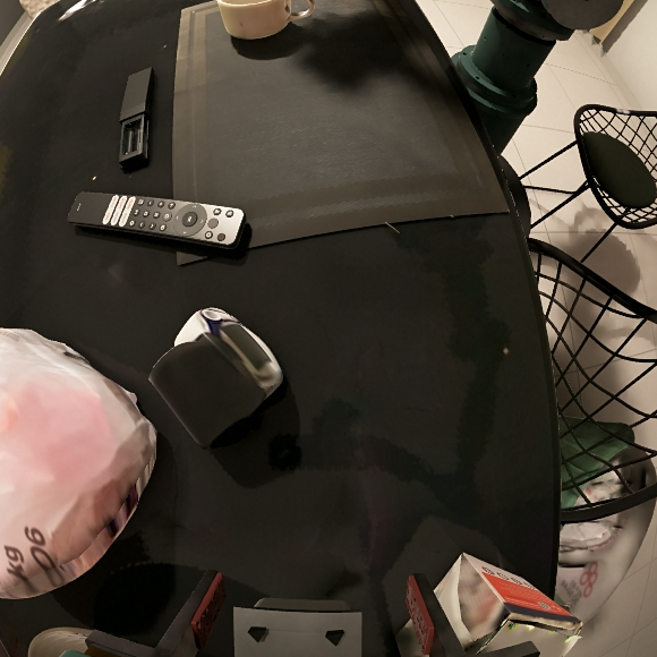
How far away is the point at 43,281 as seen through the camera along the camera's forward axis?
0.292 metres

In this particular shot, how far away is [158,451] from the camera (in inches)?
10.60

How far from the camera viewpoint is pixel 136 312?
0.287 meters

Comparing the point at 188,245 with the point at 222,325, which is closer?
the point at 222,325

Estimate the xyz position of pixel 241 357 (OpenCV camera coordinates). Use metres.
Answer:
(-0.056, 0.018, 0.222)

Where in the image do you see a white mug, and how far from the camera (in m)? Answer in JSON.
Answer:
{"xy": [253, 18], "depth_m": 0.295}

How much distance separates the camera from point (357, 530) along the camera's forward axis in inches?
10.26

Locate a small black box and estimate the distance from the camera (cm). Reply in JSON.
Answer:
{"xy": [135, 102], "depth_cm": 30.6}

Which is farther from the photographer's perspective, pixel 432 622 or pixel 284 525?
pixel 284 525

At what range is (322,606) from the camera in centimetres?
6.4

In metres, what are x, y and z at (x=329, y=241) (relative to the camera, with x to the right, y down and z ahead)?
(0.000, -0.075, 0.297)

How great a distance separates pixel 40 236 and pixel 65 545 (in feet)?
1.080

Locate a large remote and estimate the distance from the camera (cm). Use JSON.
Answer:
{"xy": [125, 211], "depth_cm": 28.4}

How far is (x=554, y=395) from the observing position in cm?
27.8

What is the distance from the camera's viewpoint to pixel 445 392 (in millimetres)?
279

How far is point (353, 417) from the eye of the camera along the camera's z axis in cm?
27.5

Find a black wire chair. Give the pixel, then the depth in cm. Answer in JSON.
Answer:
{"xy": [580, 514], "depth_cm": 36.1}

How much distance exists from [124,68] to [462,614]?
70.9 centimetres

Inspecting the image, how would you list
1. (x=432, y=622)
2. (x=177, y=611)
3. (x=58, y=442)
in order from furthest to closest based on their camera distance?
(x=177, y=611)
(x=58, y=442)
(x=432, y=622)

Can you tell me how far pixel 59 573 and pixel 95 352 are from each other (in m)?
0.199

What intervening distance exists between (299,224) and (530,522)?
0.350 meters
